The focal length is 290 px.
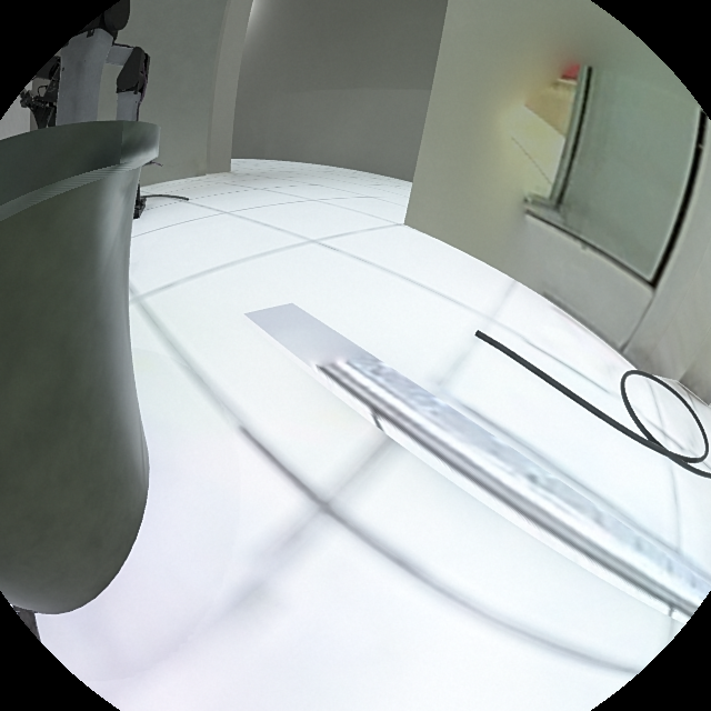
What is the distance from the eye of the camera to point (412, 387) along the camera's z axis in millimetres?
218

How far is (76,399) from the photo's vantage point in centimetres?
6.4

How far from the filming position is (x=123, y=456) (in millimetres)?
98

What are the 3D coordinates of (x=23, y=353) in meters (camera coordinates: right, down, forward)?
(-0.084, 0.000, 0.040)

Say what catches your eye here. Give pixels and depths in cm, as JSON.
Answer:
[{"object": "long pale strip", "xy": [381, 400], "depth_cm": 20.3}, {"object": "black cable", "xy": [560, 388], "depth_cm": 24.9}]

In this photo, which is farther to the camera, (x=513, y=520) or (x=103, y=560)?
(x=513, y=520)

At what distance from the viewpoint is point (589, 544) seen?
120 mm

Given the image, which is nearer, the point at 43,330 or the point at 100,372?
the point at 43,330

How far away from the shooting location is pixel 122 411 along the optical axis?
0.326 ft

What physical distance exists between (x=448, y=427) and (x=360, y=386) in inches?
2.72

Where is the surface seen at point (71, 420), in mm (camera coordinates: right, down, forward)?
(-92, 21, 62)

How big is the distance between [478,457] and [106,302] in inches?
8.41

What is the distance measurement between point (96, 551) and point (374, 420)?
17.9 cm

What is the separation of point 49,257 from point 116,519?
11.3 centimetres

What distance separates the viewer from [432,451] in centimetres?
17.4

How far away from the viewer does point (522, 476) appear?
0.164 meters

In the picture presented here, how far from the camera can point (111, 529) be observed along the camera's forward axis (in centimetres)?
8.3

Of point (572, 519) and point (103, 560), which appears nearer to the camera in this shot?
point (103, 560)
